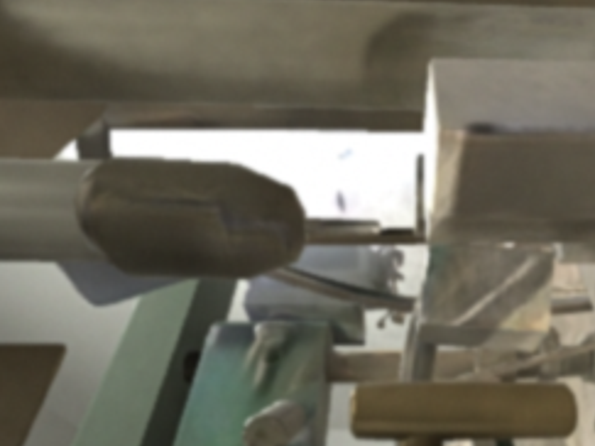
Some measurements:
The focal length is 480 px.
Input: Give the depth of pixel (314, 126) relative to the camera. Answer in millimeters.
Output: Its depth is about 342 mm.
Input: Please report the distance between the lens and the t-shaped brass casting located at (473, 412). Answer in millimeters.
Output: Roughly 87 mm.
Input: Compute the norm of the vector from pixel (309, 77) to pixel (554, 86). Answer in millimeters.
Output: Just about 130 mm.
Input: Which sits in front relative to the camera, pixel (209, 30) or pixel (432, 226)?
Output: Pixel (432, 226), by the look of it.
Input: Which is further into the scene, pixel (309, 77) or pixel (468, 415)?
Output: Pixel (309, 77) lies farther out.
